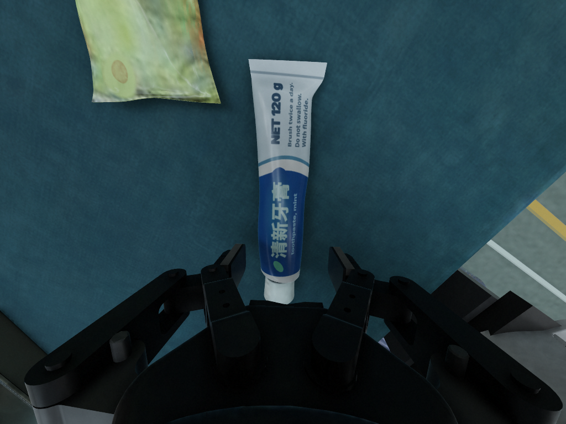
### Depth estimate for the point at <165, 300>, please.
Around 87 millimetres.

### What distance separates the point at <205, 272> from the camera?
Around 103 millimetres.

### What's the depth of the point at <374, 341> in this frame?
Around 65 millimetres.

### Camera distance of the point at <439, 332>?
Around 70 millimetres.

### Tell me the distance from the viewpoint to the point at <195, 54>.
Around 131 millimetres.

